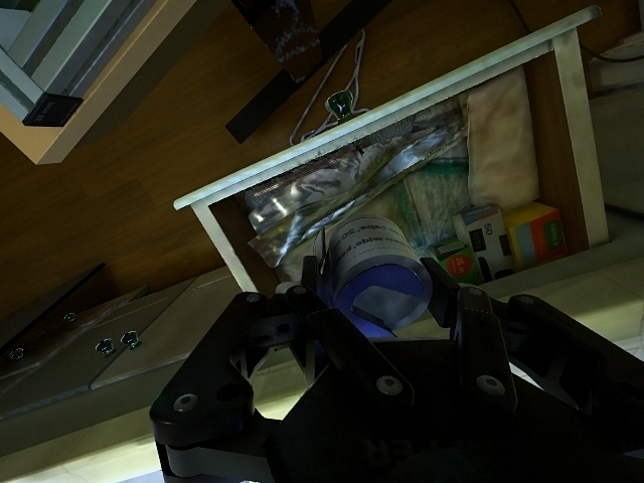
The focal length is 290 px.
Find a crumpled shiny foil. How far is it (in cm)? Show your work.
Location: (286, 231)
Edge pixels: (252, 248), (409, 133)
Span in pixels = sqrt((409 - 252)**2 + (248 - 133)**2) = 195 px
Physical span ~ 25.7 cm
Distance = focal length * physical span / span in pixels = 290 * 25.7 / 195 = 38.2 cm
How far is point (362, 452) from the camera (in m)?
0.063
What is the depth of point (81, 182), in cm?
116.7
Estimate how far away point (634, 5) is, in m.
0.882
